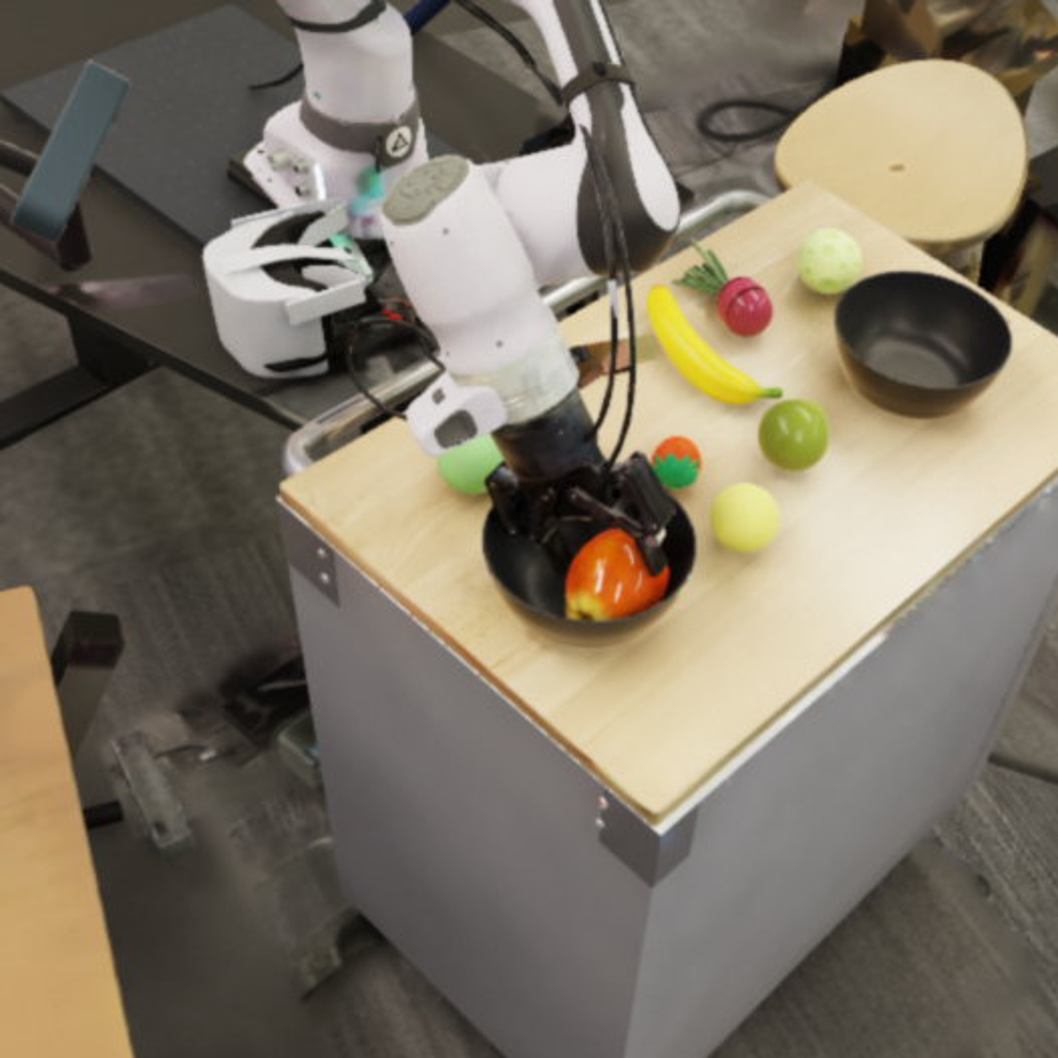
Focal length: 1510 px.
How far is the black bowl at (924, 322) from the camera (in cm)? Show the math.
Physical span ≈ 17.2 cm
Edges: (836, 345), (1011, 345)
Span in pixels = 1011 - 836 = 175 px
Depth = focal length × physical span / span in pixels = 1510 × 17.2 / 175 = 148.4 cm
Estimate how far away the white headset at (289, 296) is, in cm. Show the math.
Physical span ≈ 18.8 cm
Edges: (269, 211), (309, 375)
Span in pixels = √((309 - 269)² + (375 - 211)²) = 169 px
Depth = focal length × physical span / span in pixels = 1510 × 18.8 / 169 = 168.0 cm
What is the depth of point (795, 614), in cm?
126.7
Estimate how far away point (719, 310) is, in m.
1.468
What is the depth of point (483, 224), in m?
1.025
